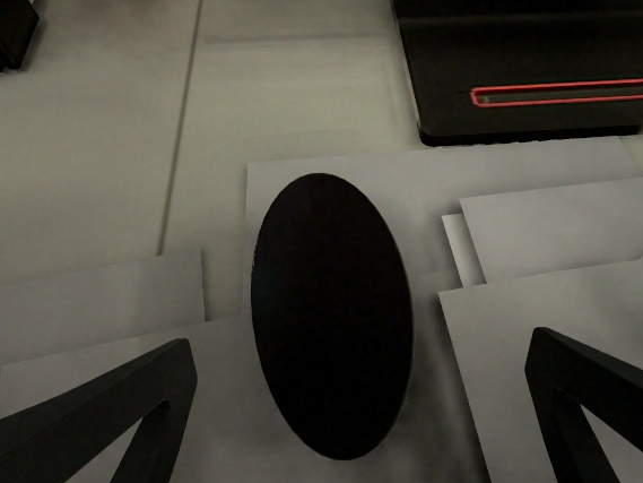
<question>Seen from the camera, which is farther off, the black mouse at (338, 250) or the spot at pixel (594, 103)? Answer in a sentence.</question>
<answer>It's the spot at pixel (594, 103).</answer>
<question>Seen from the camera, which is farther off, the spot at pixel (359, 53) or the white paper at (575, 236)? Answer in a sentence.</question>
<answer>It's the spot at pixel (359, 53).</answer>
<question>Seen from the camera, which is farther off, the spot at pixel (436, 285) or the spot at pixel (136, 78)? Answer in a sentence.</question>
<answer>It's the spot at pixel (136, 78).</answer>
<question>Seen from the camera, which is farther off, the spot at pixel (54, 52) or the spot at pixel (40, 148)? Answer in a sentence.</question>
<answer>It's the spot at pixel (54, 52).</answer>
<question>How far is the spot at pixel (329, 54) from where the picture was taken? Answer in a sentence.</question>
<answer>It's 28.6 centimetres away.</answer>
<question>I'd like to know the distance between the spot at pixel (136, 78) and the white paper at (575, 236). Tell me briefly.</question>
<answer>Straight line: 27.4 centimetres.</answer>
